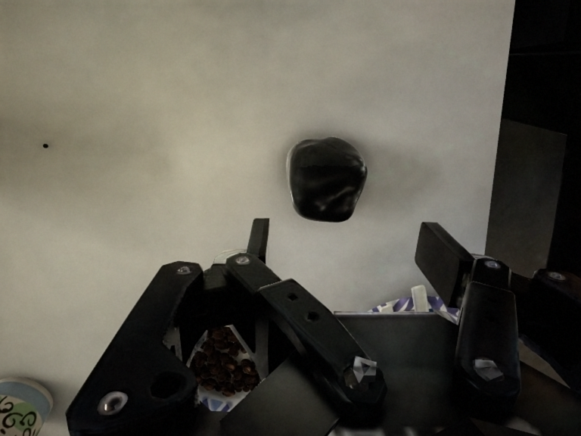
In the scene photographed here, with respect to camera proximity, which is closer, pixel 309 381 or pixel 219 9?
pixel 309 381

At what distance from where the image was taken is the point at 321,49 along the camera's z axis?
0.231 m

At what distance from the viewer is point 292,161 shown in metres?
0.227

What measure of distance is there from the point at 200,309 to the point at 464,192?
0.240 m

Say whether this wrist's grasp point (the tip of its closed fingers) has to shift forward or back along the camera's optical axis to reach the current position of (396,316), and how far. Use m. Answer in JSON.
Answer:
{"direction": "back", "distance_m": 0.074}

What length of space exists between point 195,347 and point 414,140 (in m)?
0.215

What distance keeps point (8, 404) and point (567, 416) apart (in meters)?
0.421

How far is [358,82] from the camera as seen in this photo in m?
0.240

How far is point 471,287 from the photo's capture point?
10.0cm

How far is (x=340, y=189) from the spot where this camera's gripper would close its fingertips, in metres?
0.055

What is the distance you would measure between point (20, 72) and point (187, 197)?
0.445 feet

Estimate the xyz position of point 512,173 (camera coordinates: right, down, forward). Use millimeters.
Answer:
(682, -136, 1058)

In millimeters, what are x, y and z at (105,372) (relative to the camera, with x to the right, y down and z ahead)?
(-38, 32, 72)

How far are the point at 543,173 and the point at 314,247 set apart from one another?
3.581 ft

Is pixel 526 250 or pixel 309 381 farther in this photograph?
pixel 526 250

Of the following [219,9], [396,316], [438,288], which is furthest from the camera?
[219,9]

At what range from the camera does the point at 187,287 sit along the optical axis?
103mm

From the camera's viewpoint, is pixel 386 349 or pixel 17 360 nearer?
pixel 386 349

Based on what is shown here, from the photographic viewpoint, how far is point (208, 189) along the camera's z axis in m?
0.269

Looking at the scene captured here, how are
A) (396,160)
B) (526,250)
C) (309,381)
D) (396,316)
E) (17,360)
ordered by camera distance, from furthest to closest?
(526,250) > (17,360) > (396,160) > (396,316) > (309,381)

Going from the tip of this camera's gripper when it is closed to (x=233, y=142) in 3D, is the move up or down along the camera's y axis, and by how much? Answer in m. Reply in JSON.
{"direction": "up", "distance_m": 0.063}

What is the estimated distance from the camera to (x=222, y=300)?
112 mm

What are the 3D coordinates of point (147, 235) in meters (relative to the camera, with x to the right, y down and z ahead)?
(-0.118, 0.014, 0.284)

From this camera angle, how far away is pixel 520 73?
0.487 meters

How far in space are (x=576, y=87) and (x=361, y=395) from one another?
0.446m

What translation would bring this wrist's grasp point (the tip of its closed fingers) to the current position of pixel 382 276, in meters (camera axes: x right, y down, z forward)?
(0.057, 0.045, 0.135)

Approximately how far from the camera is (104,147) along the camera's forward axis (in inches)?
10.00
